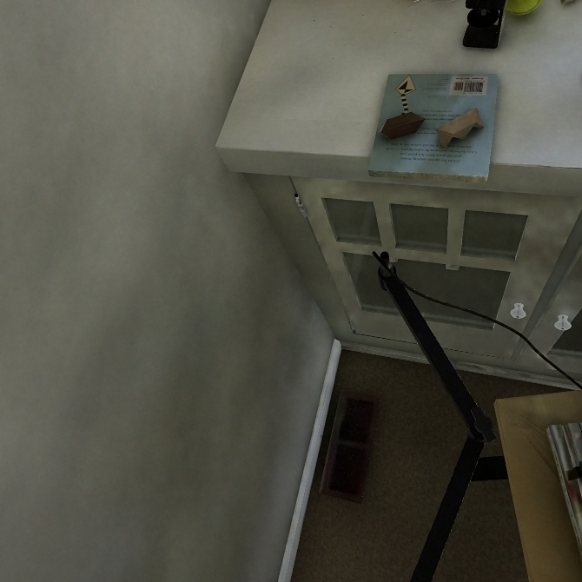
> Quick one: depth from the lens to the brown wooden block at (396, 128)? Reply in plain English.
The depth is 67.8 cm.
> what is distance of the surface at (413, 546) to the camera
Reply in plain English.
I'd estimate 143.4 cm.
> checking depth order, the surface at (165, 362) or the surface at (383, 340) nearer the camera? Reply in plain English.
Going with the surface at (165, 362).
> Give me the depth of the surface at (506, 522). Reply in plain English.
I'd say 139.9 cm.
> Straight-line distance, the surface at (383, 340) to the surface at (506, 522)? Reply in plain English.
I get 62.2 cm.
